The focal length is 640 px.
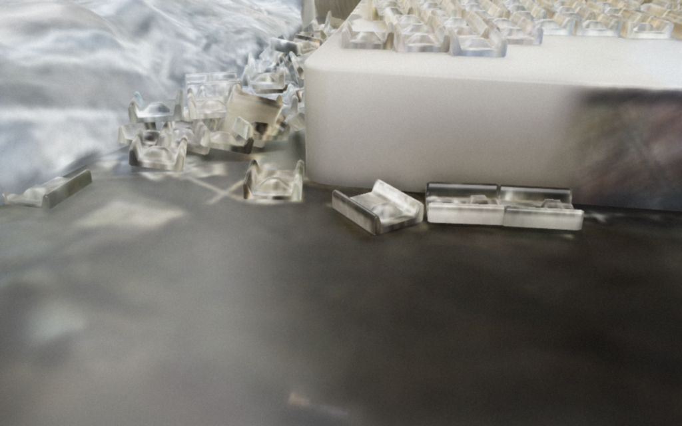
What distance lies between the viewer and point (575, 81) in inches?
5.20

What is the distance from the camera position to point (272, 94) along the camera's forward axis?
0.18 metres

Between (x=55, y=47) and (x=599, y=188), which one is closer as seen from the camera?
(x=599, y=188)

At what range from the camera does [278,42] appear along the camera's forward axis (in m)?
0.23

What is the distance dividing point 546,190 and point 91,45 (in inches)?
5.31

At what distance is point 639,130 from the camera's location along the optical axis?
0.13m

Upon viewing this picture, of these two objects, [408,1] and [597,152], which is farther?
[408,1]

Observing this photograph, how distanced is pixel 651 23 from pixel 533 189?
0.08m

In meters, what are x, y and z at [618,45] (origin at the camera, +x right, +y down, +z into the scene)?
(0.073, -0.044, 0.170)

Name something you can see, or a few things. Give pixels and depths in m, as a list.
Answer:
- connector [553, 213]: 0.130 m

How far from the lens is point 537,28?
0.547 ft

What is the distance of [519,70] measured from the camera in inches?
5.51

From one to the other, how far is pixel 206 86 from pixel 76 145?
0.141ft

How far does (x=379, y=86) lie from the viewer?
139mm

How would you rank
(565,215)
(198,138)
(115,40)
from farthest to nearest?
1. (115,40)
2. (198,138)
3. (565,215)

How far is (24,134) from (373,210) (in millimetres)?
83

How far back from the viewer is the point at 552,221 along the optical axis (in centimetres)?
13.1

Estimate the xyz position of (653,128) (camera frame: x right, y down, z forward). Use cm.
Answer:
(6.5, -1.7, 13.3)
